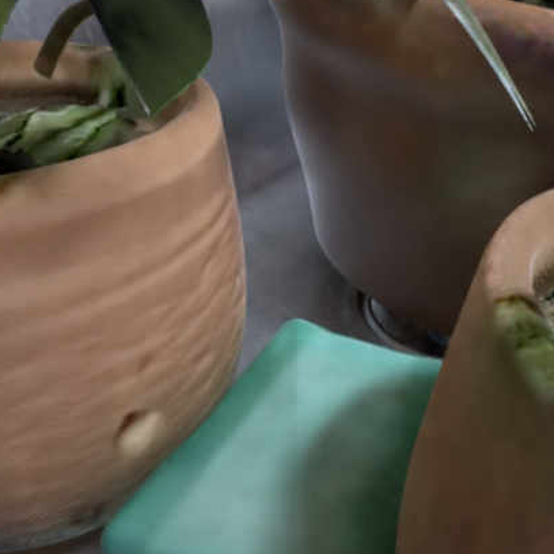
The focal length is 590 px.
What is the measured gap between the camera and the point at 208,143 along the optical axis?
0.383 ft

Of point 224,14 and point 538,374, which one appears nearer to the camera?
point 538,374

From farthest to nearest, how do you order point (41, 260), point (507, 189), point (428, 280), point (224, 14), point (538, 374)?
1. point (224, 14)
2. point (428, 280)
3. point (507, 189)
4. point (41, 260)
5. point (538, 374)

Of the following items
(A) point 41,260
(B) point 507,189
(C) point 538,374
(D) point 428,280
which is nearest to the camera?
(C) point 538,374

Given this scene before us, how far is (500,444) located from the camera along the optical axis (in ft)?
0.20

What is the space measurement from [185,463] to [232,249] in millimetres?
48

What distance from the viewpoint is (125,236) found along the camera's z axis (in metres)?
0.10

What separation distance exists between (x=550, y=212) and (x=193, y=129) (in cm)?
6.4

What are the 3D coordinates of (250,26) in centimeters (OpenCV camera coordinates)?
(-1.3, -13.3, 32.8)

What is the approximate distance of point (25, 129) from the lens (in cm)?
15.2

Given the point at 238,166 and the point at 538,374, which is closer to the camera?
the point at 538,374

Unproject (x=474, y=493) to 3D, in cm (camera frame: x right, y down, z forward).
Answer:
(2.3, 2.5, 6.5)

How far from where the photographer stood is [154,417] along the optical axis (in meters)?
0.12

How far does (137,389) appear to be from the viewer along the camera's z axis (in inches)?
4.34

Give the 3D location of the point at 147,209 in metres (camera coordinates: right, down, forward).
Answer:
(-0.022, -0.011, 0.101)

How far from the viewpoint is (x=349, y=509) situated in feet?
0.38

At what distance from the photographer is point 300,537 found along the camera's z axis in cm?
11.0

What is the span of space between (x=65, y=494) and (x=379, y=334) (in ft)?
0.47

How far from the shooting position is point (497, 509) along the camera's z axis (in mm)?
60

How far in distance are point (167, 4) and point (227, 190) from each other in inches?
1.41

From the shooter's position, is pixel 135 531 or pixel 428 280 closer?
pixel 135 531

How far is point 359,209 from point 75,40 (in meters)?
0.13

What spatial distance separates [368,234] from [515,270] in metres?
0.14
